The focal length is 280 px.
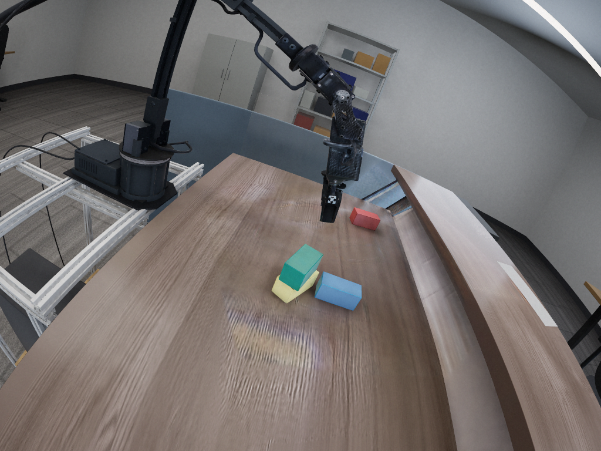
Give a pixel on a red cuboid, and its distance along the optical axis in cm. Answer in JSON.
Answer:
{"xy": [357, 216], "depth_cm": 61.4}

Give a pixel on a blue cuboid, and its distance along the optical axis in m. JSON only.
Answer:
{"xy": [347, 299], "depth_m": 0.379}

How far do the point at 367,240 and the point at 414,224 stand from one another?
195 millimetres

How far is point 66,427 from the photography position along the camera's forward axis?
134mm

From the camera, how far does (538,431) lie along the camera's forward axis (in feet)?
0.42

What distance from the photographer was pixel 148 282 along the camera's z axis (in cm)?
30.5

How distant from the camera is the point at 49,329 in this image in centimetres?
19.6

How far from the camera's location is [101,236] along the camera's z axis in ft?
1.11

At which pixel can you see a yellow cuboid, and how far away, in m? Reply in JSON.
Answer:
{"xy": [277, 289], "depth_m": 0.362}

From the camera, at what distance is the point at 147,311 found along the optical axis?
272 millimetres

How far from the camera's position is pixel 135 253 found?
13.12 inches

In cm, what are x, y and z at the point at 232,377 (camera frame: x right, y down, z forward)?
(-6.7, 14.9, 24.7)

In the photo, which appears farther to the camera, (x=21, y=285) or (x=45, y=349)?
(x=21, y=285)

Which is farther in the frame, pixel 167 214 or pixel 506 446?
pixel 167 214

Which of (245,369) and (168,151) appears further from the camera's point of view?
(168,151)

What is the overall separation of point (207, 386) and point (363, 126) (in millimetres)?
351

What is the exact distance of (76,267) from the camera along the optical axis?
0.912 feet

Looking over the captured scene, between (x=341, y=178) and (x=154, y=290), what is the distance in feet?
0.91

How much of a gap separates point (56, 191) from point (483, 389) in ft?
2.38

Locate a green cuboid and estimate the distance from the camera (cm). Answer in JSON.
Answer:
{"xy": [294, 277], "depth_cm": 33.8}

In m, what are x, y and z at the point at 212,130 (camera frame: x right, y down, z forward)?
(-0.310, -0.333, 0.930)
